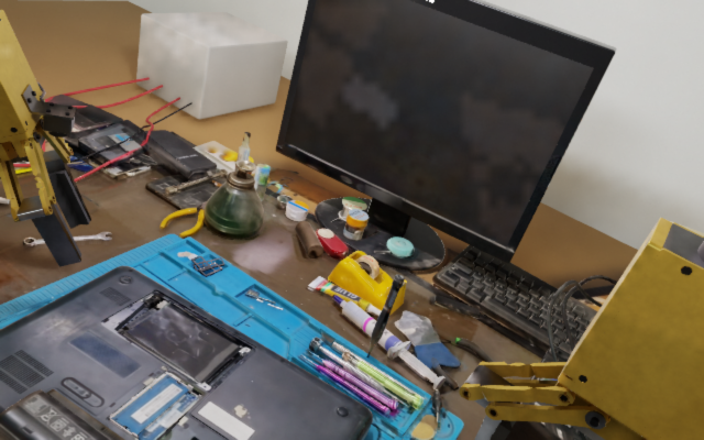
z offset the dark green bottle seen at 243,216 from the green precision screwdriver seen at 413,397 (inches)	7
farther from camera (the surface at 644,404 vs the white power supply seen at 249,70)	white power supply seen at 249,70
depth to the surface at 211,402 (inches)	21
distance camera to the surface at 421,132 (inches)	32
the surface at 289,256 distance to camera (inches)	32
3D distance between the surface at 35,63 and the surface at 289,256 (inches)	30
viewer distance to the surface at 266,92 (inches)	50
